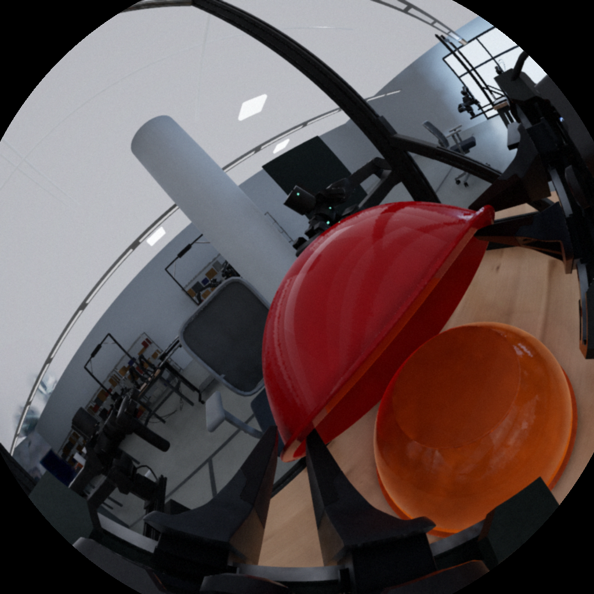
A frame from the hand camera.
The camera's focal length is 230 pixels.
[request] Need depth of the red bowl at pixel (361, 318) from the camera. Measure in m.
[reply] 0.082 m
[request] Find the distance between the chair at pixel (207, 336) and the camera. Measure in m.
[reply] 1.132 m
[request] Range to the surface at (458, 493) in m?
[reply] 0.078 m
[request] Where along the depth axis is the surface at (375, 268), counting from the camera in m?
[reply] 0.089 m
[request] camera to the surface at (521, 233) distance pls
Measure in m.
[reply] 0.088 m
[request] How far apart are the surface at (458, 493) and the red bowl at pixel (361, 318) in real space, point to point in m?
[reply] 0.135 m
